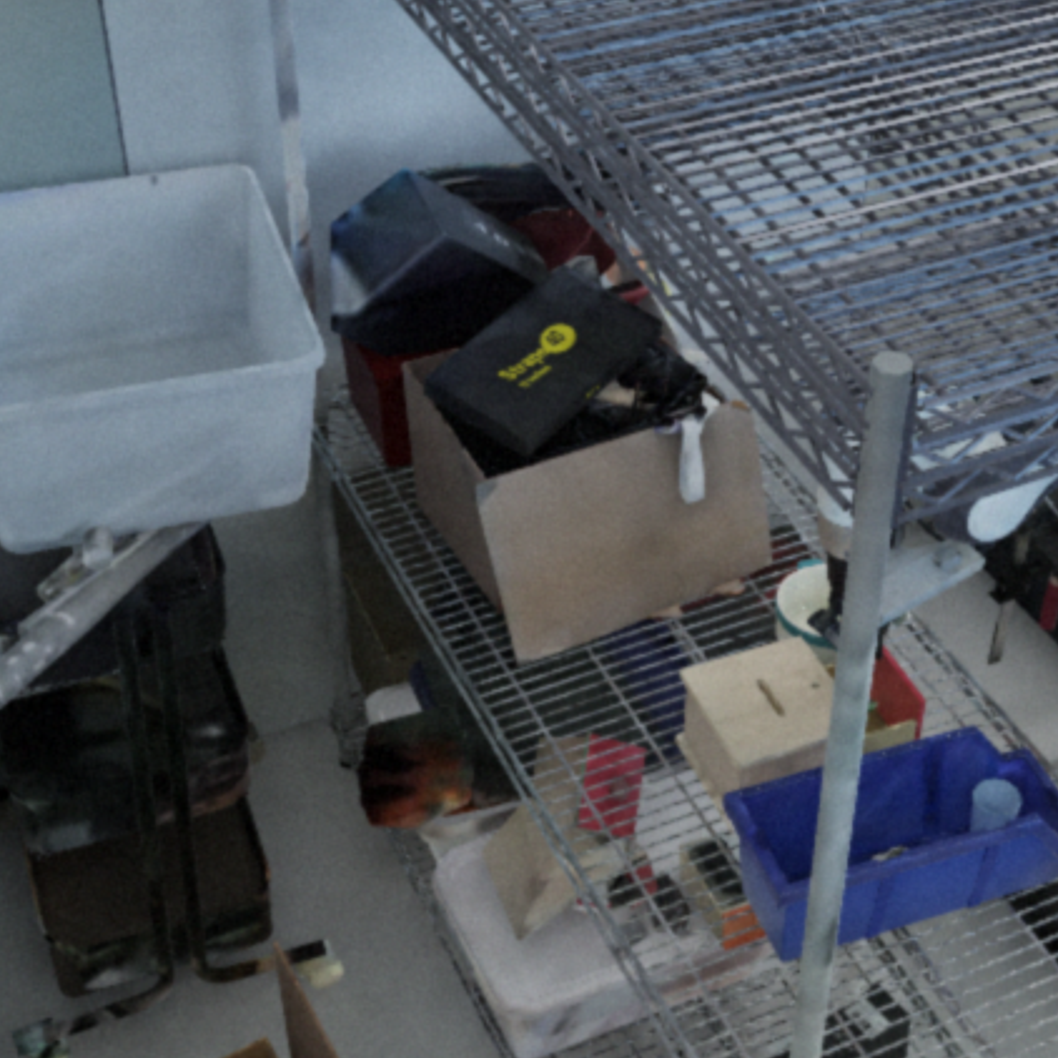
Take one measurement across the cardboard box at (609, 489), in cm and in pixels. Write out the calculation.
True span ≈ 42.3 cm
Edges: (426, 516), (762, 468)
Span in the image = √((762 − 426)² + (516 − 468)²) = 339 px
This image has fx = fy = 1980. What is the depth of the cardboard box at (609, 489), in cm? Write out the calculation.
Distance = focal length × true span / span in the image = 1980 × 42.3 / 339 = 247.1 cm
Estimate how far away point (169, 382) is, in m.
2.173
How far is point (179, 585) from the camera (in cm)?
250.1
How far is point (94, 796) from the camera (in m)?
2.459
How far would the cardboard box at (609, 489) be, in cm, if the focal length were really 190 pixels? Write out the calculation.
Distance = focal length × true span / span in the image = 190 × 42.3 / 339 = 23.7 cm
